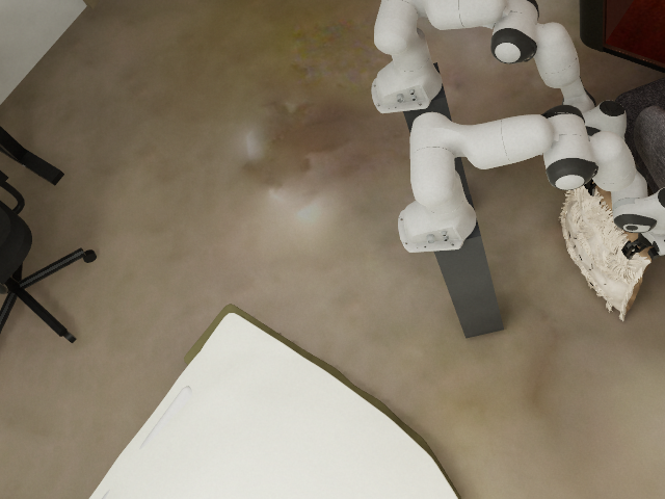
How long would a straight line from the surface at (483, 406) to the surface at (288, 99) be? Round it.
1.6 m

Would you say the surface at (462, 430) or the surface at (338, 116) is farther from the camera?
the surface at (338, 116)

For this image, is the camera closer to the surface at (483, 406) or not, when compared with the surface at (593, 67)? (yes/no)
yes

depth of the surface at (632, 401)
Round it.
2.8 m

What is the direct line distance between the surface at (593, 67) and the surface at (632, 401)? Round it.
1.4 m

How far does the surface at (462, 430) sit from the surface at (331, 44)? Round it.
1.9 m

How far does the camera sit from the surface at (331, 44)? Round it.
3.8 m

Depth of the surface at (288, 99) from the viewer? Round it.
3.7 m

